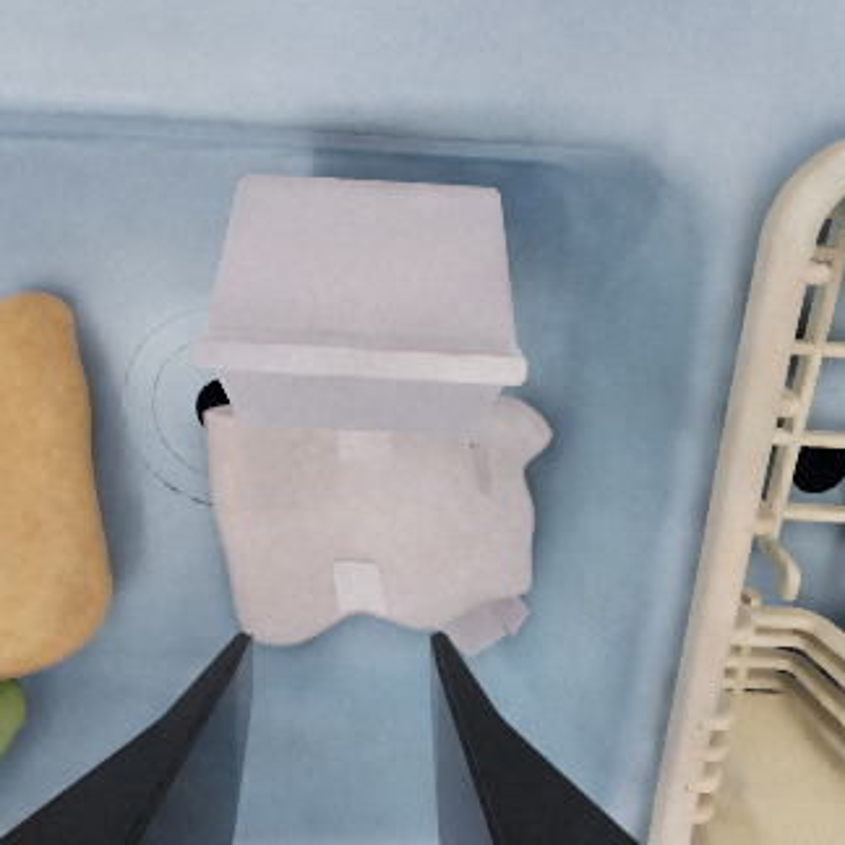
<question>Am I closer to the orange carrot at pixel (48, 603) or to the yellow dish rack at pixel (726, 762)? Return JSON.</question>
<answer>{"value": "orange carrot"}</answer>
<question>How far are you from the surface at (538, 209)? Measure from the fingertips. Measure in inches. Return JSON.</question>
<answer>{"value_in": 4.8}</answer>
